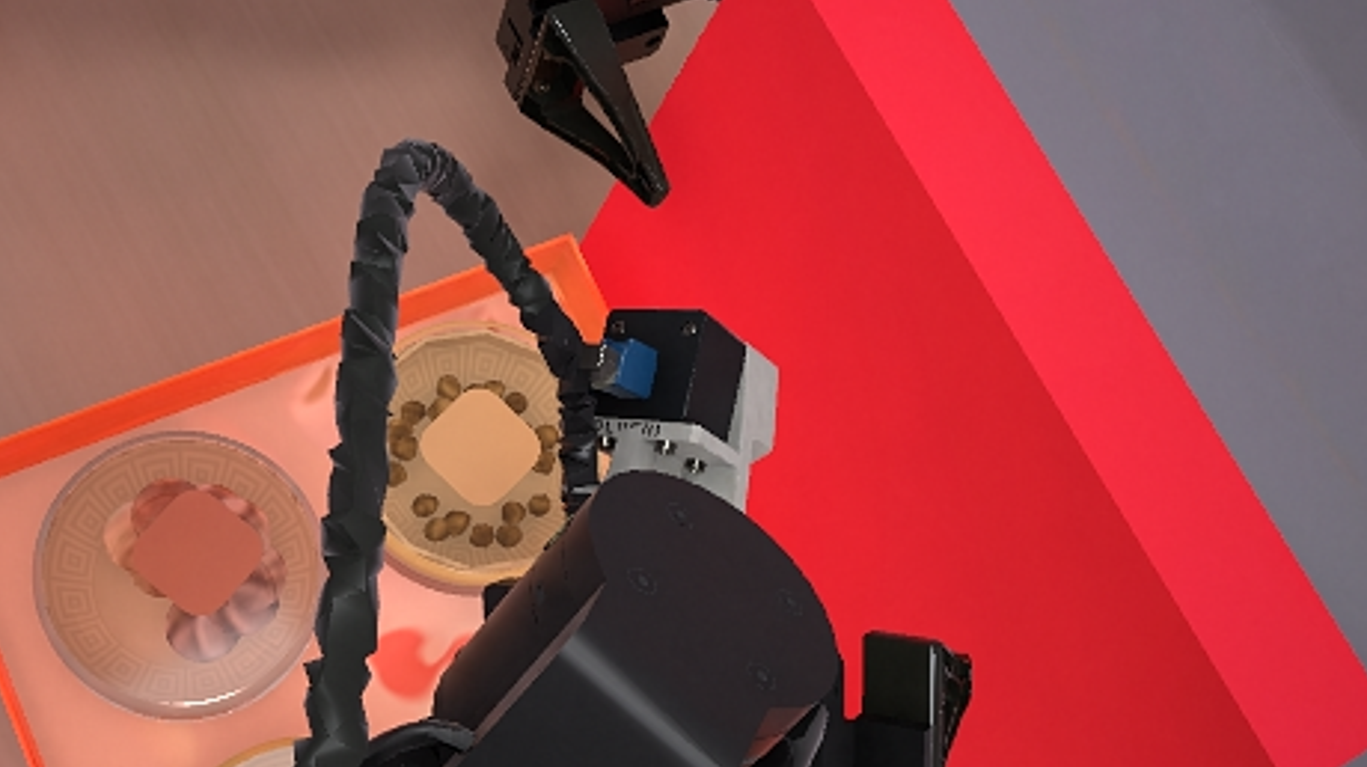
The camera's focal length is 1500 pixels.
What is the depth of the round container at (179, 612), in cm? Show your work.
True size ≈ 11.2 cm
Opposite edges: (179, 431), (179, 715)
Size in the image = 715 - 431 = 284 px
Depth = focal length · true size / size in the image = 1500 · 11.2 / 284 = 59.2 cm
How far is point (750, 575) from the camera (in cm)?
28.7
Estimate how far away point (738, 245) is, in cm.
55.1
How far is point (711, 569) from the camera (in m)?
0.281
